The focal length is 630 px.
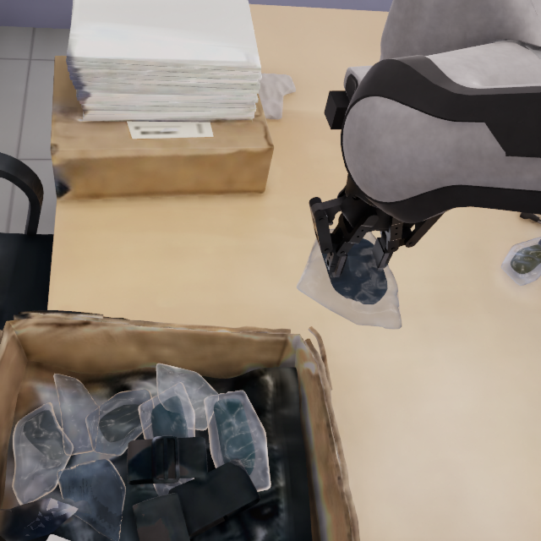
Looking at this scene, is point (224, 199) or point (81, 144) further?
point (224, 199)

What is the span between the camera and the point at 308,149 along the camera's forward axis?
3.864 feet

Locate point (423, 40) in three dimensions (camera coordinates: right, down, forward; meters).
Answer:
(0.105, -0.158, 0.434)

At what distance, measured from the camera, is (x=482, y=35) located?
41.7 cm

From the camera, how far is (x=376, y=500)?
2.510 ft

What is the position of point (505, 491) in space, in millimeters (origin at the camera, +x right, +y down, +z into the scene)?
(296, 279, 796)

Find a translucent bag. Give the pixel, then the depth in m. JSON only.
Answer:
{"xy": [228, 443], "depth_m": 0.639}

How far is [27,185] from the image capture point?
3.683 feet

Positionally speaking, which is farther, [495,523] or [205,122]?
[205,122]

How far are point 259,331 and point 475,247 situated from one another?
1.752 feet

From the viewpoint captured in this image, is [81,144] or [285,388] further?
[81,144]

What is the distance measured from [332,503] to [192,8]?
0.807 m

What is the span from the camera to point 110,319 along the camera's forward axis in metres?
0.676

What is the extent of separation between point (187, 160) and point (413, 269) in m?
0.401

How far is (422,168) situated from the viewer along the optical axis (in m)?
0.351

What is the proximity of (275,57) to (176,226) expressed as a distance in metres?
0.549

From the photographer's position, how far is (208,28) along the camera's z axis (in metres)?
1.006

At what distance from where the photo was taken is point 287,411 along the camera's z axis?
0.710 m
